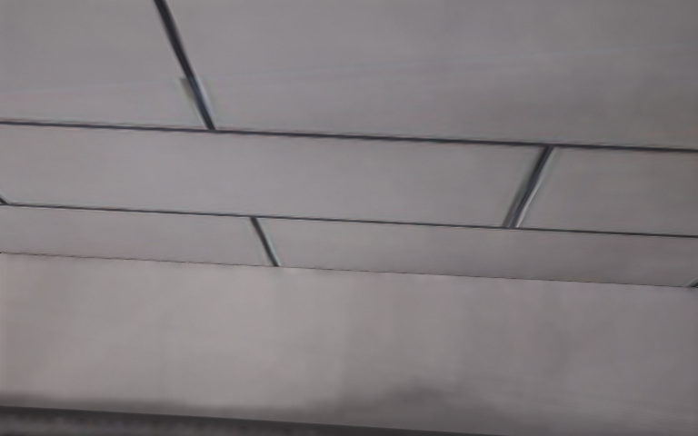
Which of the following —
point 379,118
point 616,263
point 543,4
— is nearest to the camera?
point 543,4

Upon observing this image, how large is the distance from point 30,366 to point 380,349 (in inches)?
3.21

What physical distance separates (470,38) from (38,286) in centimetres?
13.6

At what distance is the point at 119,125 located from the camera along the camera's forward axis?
111 millimetres

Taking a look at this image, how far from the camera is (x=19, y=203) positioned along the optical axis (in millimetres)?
147

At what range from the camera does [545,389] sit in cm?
16.8

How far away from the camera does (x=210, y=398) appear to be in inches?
6.68

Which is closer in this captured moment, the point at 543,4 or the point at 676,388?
the point at 543,4

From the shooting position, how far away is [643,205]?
128 mm

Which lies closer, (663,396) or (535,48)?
(535,48)

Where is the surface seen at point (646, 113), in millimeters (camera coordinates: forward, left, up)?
(97, -39, 14)

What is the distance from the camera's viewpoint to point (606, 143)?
10.7 centimetres

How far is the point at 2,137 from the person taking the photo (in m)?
0.117

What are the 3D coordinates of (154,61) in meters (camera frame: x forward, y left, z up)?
(0.092, 0.024, 0.019)

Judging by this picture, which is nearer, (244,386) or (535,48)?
(535,48)

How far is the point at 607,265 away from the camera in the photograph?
16.3 cm

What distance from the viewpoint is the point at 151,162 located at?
0.123 meters

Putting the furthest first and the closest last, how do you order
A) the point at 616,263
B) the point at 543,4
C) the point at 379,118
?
the point at 616,263 > the point at 379,118 > the point at 543,4

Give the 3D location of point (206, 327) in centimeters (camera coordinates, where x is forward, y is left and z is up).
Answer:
(17.5, 3.3, -2.6)

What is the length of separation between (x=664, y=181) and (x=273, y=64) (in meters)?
0.066

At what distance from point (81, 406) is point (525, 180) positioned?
0.372 feet

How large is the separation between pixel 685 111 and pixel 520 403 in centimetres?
9.0

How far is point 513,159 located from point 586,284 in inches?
2.90
